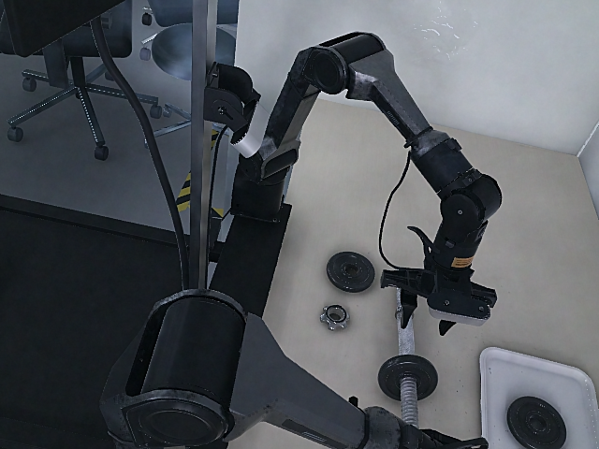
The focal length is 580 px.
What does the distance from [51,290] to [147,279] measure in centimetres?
15.5

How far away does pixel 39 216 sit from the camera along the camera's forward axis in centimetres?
106.3

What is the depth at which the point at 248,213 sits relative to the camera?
1090 millimetres

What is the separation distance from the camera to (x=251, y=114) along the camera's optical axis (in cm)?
60.4

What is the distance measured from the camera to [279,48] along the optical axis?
1413 millimetres

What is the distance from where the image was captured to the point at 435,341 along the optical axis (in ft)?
3.319

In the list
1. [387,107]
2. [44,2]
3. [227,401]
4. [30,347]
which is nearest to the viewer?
[227,401]

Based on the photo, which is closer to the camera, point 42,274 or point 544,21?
point 42,274

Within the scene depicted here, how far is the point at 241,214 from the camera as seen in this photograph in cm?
108.4

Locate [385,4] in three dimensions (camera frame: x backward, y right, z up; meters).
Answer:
(-1.293, 0.192, 0.494)

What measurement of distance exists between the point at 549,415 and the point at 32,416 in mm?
786

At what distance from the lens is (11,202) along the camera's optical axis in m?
1.069

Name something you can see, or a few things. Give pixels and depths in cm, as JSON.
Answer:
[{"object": "office chair", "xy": [77, 46], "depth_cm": 215.4}, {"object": "silver dumbbell bar", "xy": [408, 416], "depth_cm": 83.1}, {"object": "silver star nut", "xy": [327, 317], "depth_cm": 99.4}, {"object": "black plate", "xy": [544, 410], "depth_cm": 92.9}]

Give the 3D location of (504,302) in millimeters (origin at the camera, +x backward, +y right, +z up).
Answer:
(-1098, 389, -149)

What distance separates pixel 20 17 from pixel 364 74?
44.0 cm

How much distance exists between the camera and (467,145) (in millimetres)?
1441

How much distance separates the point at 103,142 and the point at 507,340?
175.2 centimetres

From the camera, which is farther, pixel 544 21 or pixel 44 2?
pixel 544 21
